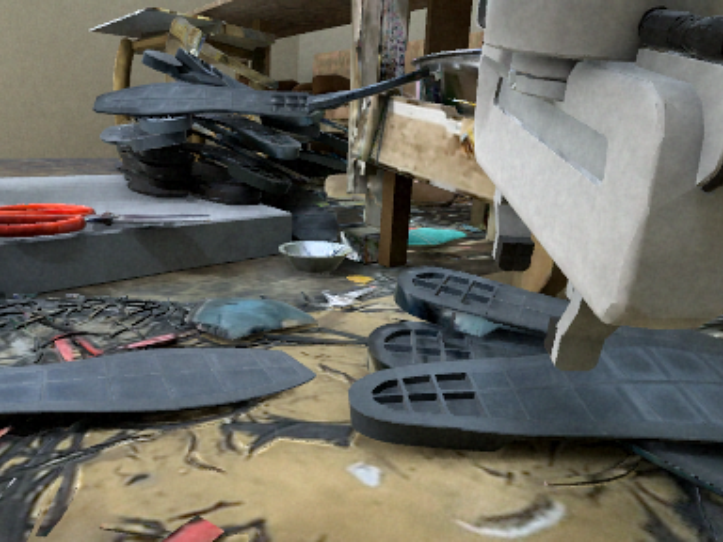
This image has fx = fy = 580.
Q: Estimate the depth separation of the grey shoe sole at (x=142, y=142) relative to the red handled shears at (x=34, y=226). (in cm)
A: 22.0
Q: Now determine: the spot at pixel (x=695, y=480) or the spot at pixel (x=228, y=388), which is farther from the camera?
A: spot at pixel (x=228, y=388)
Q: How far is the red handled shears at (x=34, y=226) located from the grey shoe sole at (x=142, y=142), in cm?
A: 25.3
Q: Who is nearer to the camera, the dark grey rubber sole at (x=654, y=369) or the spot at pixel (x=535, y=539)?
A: spot at pixel (x=535, y=539)
